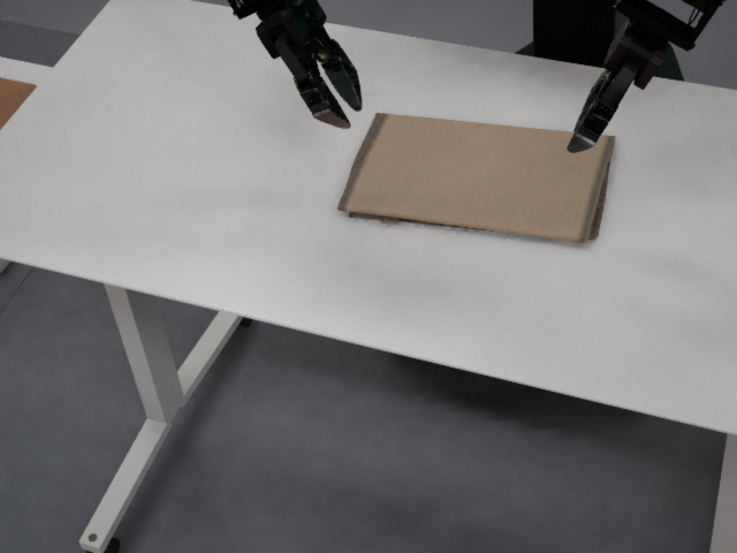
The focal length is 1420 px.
How far away does pixel (495, 522) sit from the point where this was shot, in metres? Number only.
2.47
Pick the nearer of pixel (567, 52) and pixel (526, 311).
pixel (526, 311)
Quick sanity check: pixel (154, 7) more than 1.2 m out from the camera? Answer yes or no.
Yes
depth of the tan rectangular sheet near (410, 151)
I need it in metres. Number only.
1.95
depth check: pixel (283, 305) vs pixel (560, 8), which is farther
pixel (560, 8)
Pixel (484, 121) — depth, in metres? Number only.
2.00
Quick check: how far is pixel (495, 522) from the tan rectangular sheet near (410, 151), in metres? Number only.
0.81
